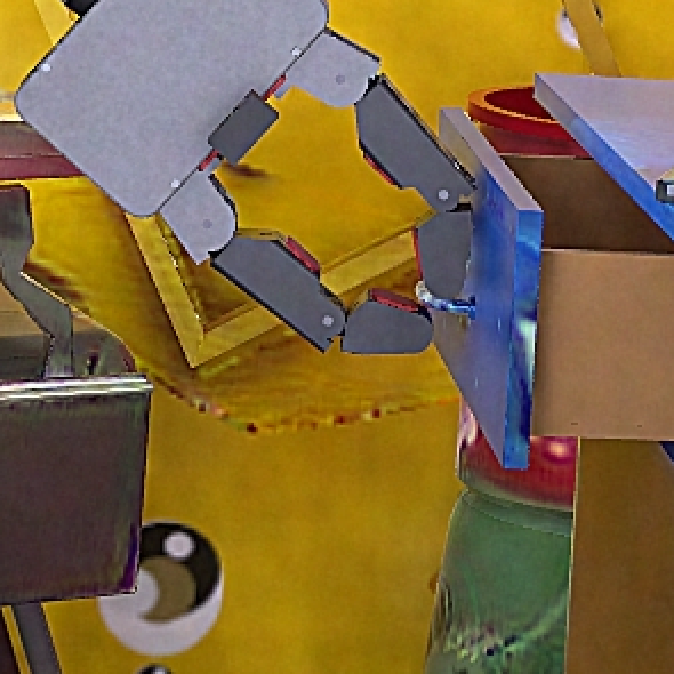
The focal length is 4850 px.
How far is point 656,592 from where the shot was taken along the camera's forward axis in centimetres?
291.2

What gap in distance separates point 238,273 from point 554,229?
1.020ft

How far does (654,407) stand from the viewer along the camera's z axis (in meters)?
2.834

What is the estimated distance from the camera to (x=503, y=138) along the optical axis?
12.392 ft

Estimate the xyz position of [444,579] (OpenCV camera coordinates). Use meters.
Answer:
(0.086, 0.194, 3.878)

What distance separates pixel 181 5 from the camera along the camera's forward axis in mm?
2935

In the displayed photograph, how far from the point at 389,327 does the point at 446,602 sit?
0.919 meters

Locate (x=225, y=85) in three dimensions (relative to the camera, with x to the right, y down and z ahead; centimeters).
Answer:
(-6.8, -15.3, 294.3)

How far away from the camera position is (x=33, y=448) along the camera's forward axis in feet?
10.272

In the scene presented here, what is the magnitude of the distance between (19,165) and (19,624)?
0.443m

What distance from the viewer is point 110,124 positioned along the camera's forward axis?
116.06 inches

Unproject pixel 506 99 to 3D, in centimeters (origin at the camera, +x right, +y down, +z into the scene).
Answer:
(13.6, -19.1, 390.3)

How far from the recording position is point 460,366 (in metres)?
3.039

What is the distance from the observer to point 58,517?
314.6cm

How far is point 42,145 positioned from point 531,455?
0.771 metres

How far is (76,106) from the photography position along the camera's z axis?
9.665 ft
